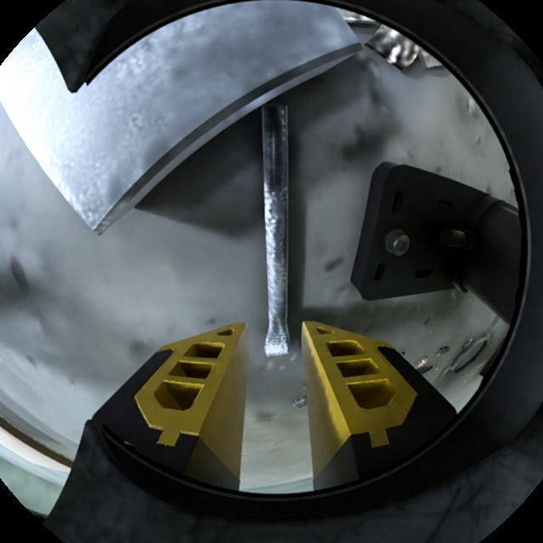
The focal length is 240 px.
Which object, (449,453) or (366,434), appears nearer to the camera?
(449,453)

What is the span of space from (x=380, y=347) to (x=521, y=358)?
63 millimetres

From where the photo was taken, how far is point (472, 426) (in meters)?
0.009

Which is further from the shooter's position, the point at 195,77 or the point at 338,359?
the point at 338,359

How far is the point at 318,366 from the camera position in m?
0.064

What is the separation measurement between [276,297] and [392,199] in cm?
6.8

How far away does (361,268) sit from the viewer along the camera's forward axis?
107mm

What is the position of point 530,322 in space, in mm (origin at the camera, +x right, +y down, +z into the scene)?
(17, 3, 9)

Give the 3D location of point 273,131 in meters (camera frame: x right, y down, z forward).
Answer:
(0.001, -0.049, 0.072)

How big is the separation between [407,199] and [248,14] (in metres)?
0.093

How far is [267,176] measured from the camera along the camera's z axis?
82mm

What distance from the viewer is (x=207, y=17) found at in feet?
0.102

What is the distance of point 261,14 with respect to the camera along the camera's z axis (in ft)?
0.107

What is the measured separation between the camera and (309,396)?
7.8 cm

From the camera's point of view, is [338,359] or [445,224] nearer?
[338,359]

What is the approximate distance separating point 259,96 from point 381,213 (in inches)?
2.71

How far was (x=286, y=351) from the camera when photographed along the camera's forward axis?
14.0 centimetres
